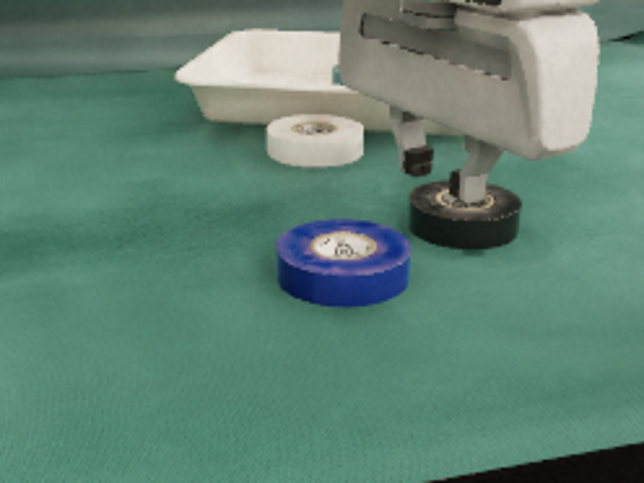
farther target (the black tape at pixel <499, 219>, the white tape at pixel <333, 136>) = the white tape
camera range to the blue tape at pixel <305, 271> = 17.6in
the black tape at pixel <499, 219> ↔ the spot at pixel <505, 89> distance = 3.3in
